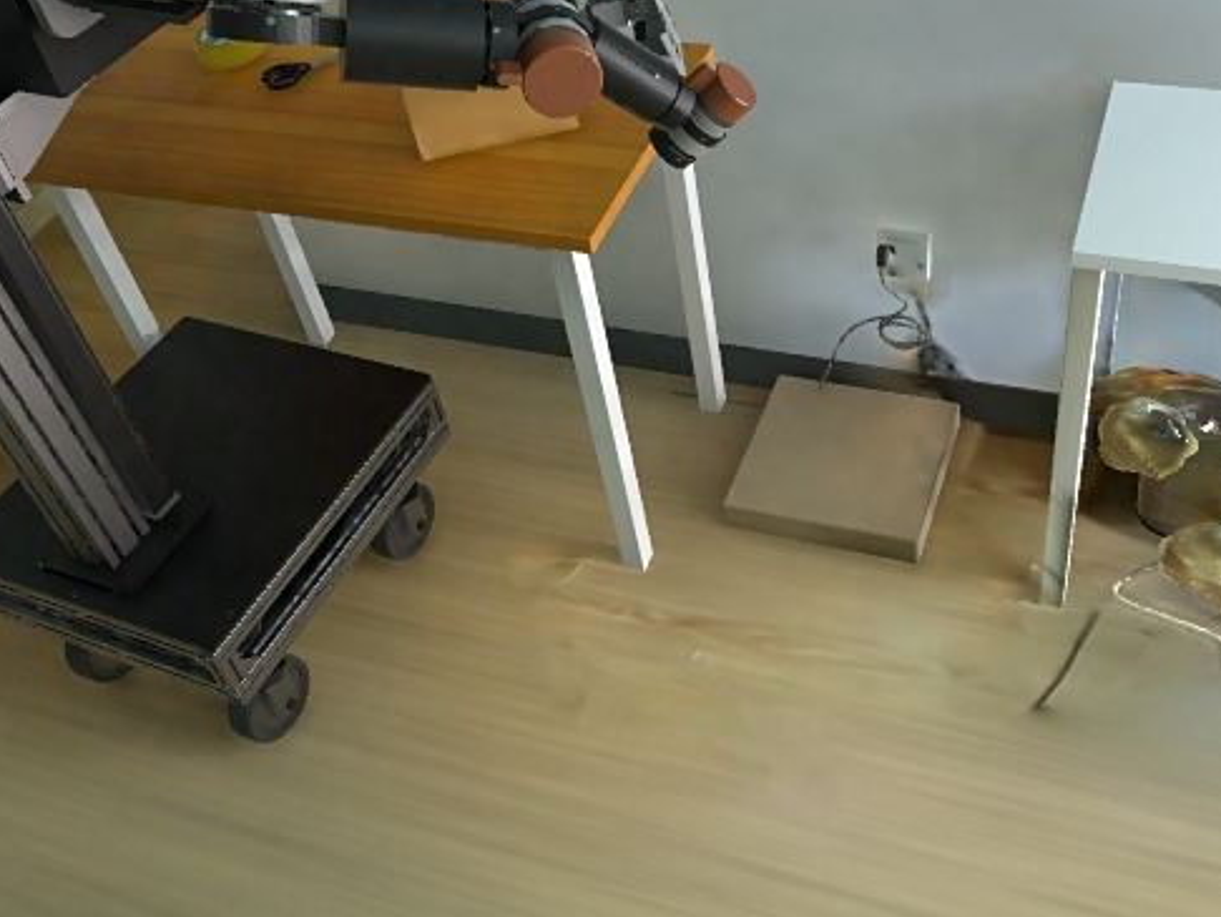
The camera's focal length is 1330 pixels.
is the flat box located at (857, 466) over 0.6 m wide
no
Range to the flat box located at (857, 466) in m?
2.31 m
